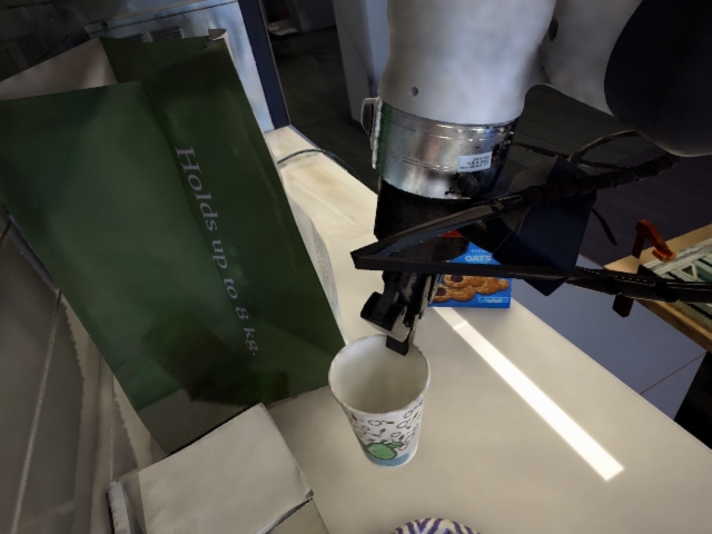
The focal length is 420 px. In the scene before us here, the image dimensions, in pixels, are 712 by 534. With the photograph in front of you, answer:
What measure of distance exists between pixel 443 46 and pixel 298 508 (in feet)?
1.237

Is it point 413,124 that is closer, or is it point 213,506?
point 413,124

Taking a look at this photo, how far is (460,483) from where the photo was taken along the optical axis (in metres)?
0.478

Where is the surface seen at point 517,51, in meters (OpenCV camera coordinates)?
(0.081, -0.108, 0.211)

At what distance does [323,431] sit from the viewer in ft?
1.830

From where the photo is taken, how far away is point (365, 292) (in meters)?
0.770

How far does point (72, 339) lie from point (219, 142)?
321 millimetres

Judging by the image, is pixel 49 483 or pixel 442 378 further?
pixel 442 378

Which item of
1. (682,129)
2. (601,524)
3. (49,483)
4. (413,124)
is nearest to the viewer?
(682,129)

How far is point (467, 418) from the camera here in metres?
0.539

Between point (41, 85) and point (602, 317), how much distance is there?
1912 mm

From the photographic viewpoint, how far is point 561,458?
1.580 ft

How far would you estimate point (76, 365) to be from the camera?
0.506 metres

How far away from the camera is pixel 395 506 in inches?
18.46

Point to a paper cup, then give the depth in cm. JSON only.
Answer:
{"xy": [361, 375], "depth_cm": 41.8}

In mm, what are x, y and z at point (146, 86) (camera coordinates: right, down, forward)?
(-209, -180, 420)

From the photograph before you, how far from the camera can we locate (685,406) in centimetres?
82.5

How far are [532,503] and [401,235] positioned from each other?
1.274ft
